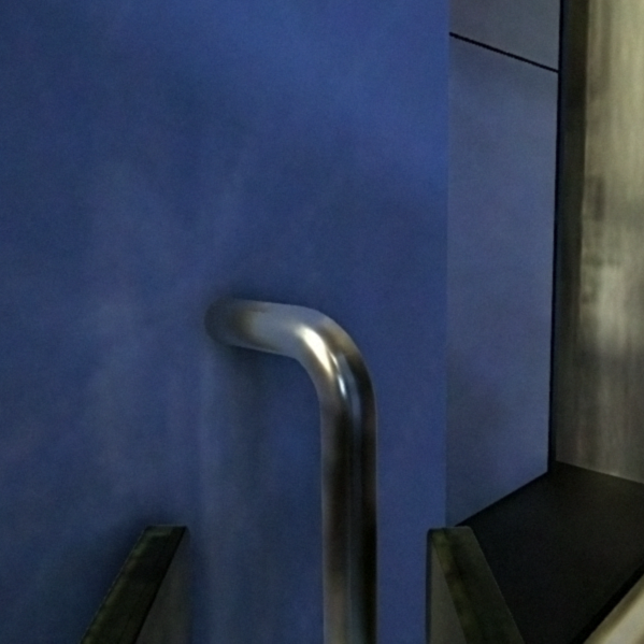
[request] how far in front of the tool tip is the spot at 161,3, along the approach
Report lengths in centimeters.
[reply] 0.8
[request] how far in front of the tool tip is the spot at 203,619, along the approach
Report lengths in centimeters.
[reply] 0.7
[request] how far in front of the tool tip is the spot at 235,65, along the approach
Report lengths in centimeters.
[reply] 1.7
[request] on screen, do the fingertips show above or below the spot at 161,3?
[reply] below
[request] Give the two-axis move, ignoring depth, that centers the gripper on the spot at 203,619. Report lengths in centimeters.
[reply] left: 1.9, down: 1.2
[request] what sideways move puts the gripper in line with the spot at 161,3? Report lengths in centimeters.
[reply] left: 2.3
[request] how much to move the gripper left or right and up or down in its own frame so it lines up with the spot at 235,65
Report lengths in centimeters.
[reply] left: 1.3, up: 8.5
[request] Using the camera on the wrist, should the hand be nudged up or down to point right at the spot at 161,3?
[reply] up
